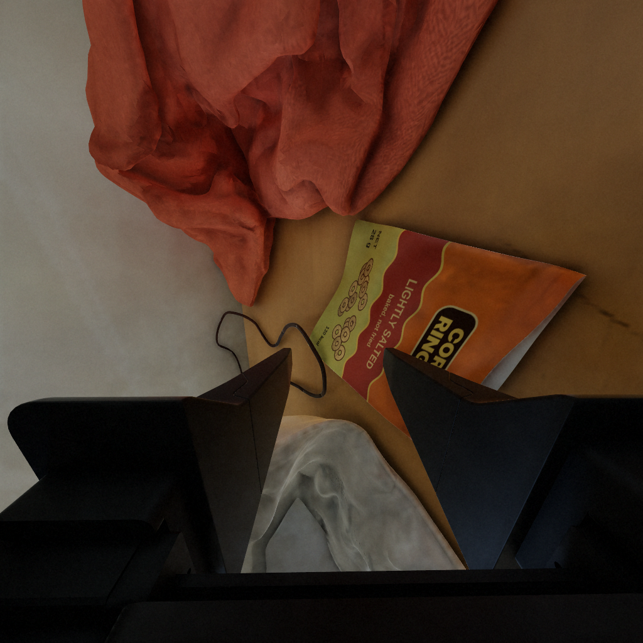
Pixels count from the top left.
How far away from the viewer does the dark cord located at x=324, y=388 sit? 0.201 m
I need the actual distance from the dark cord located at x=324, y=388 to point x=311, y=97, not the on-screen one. 0.213 m
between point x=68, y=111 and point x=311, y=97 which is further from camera point x=68, y=111
